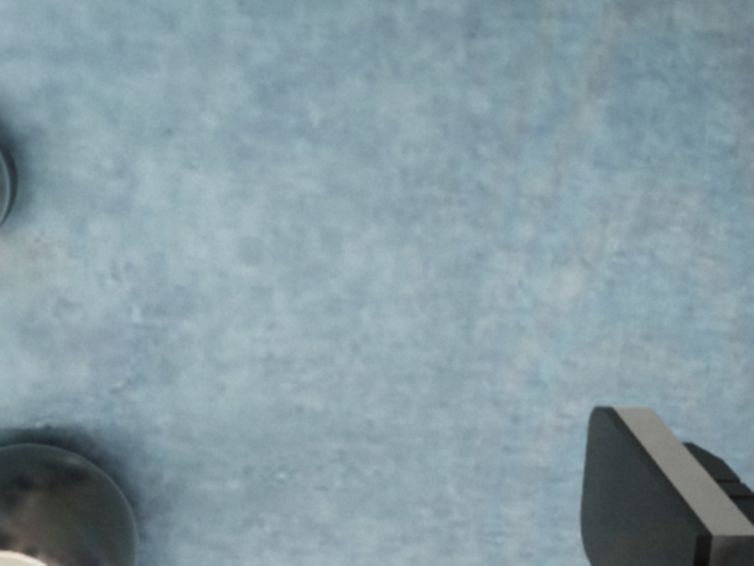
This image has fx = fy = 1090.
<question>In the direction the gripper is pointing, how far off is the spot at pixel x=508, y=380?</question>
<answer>0.285 m.</answer>
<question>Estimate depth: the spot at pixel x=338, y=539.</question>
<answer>0.475 m.</answer>
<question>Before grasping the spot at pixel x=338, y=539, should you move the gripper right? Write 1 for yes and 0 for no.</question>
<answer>1</answer>
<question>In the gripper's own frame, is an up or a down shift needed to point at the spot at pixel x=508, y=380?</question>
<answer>Down.</answer>
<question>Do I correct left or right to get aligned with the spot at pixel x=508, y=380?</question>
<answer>Right.</answer>
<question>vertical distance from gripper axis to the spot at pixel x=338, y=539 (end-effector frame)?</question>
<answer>Down: 0.176 m.</answer>
